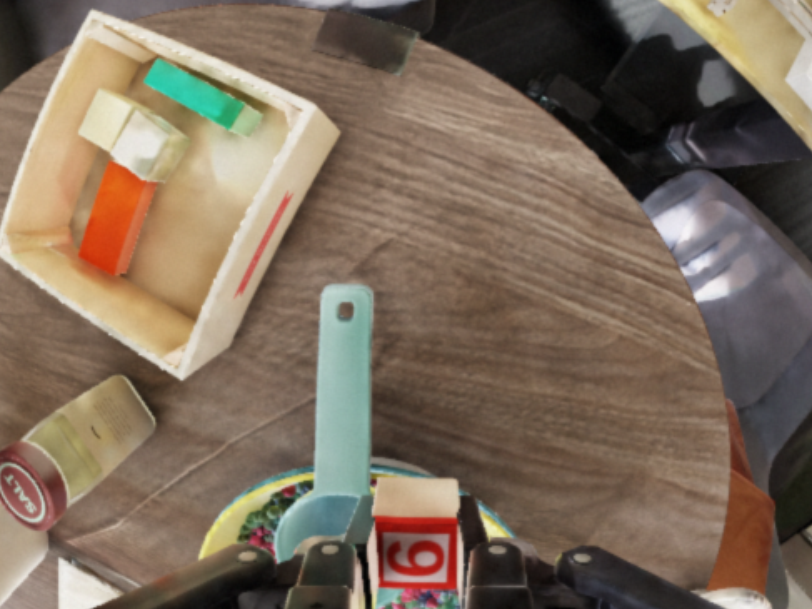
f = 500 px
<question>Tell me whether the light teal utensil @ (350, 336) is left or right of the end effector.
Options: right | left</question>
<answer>left</answer>
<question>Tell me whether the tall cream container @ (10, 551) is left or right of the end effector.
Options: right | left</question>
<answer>left</answer>
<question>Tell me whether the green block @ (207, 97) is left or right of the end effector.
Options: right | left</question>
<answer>left</answer>
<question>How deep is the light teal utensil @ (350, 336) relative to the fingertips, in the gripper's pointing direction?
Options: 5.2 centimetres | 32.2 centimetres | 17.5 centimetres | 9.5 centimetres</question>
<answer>5.2 centimetres</answer>
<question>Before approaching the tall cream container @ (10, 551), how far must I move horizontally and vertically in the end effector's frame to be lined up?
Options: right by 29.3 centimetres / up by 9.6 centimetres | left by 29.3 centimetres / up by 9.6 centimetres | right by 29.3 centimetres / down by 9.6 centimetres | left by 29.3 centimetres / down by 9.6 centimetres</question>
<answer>left by 29.3 centimetres / down by 9.6 centimetres</answer>
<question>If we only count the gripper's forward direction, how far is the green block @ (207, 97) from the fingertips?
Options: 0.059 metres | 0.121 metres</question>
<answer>0.059 metres</answer>
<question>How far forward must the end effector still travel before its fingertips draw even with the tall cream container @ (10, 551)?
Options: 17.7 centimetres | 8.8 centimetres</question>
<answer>8.8 centimetres</answer>
